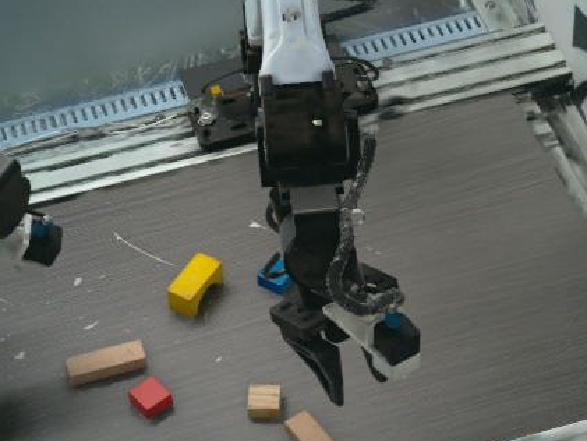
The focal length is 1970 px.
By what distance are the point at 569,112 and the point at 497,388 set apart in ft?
1.413

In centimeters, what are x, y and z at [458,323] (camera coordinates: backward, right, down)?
(-192.4, 16.1, 10.0)

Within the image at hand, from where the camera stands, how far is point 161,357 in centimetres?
190.7

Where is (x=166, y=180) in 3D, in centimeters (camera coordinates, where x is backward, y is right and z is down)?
(-207.2, -13.3, -4.2)

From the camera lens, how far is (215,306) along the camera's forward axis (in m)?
1.950

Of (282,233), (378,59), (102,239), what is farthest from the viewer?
(378,59)

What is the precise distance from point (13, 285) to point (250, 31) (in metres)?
0.348

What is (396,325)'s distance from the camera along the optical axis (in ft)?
5.384

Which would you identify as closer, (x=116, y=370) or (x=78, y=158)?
(x=116, y=370)

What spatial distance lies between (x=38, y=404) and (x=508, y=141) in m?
0.580

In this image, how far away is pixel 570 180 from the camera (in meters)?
2.064

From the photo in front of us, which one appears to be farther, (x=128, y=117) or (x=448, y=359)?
(x=128, y=117)

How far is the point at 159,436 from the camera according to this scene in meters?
1.843

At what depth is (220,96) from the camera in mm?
2136

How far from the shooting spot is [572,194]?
2.063 meters

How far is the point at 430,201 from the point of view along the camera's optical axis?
2037 mm

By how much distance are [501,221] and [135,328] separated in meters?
0.391
